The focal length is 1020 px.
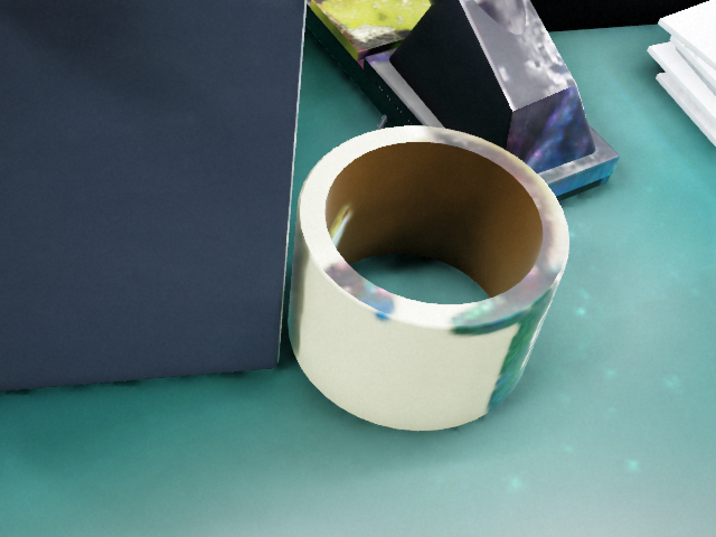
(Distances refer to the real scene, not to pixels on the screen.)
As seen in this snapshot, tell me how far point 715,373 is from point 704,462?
4.1cm

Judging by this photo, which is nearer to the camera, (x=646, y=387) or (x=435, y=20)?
(x=646, y=387)

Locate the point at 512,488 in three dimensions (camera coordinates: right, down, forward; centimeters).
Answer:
(5.3, 7.5, 34.9)

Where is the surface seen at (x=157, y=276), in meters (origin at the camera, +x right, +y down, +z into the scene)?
(-0.062, 0.003, 0.317)

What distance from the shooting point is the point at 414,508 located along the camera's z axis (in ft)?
1.118

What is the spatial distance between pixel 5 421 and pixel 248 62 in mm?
164

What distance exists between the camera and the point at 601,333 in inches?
15.61

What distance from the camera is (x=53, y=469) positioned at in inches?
13.25

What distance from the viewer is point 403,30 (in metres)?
0.476

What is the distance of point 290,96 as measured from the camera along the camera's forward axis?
27.0 centimetres

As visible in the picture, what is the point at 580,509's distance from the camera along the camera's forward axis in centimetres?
34.7

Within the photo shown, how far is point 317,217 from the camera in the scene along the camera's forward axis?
1.103 feet

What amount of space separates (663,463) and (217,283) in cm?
17.0

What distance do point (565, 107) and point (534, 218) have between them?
81 mm

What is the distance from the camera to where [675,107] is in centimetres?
49.0

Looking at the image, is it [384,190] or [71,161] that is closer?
[71,161]

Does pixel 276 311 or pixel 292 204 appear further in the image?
pixel 292 204

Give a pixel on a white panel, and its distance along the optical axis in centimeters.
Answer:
(684,49), 47.9 centimeters
